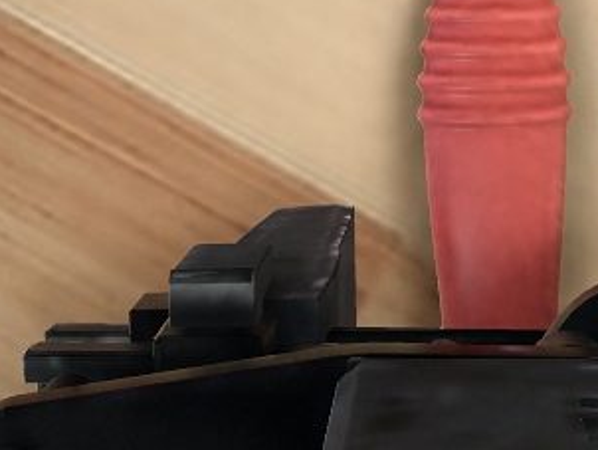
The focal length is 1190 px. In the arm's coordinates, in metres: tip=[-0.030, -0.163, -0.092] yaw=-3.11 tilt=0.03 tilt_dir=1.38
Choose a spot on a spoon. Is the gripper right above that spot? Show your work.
Spoon: pixel (478, 0)
Going straight down, the gripper lands at: (473, 257)
Offset right in the image ≈ 0.001 m
Offset up in the image ≈ 0.039 m
Image right, in the arm's axes = (cos(yaw), sin(yaw)) = (cos(-3.11), sin(-3.11)) = (-1.000, -0.032)
Image up, in the arm's axes = (-sin(yaw), cos(yaw)) = (0.032, -1.000)
Move = offset right × image right + offset up × image up = 0.001 × (-1.000, -0.032) + 0.039 × (0.032, -1.000) = (0.000, -0.039) m
Goal = tip + move = (-0.030, -0.163) + (0.000, -0.039) = (-0.030, -0.202) m
Distance to move = √(0.000² + (-0.039)²) = 0.039 m
Lined up (within 0.02 m)? 0.039 ≥ 0.02, so no
